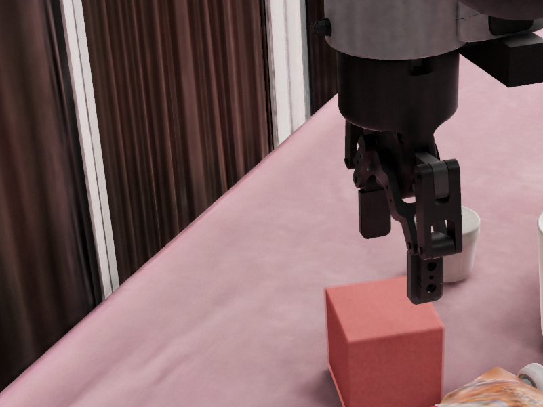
The red block near [396, 352] lies at roughly 26.7 inches from the camera.
Subtracting the depth of the surface at [428, 1] from that of the surface at [379, 229] gives 6.4 inches.
Relative to the camera, the surface at [272, 240] sits at a depth of 36.6 inches.
The 3D distance between the red block near [396, 352] and the surface at [379, 229] comes to 3.5 inches.
As far as I can tell, the surface at [33, 148] is 30.2 inches from the camera.
The camera's distance to the surface at [462, 42] comes out to 22.8 inches.
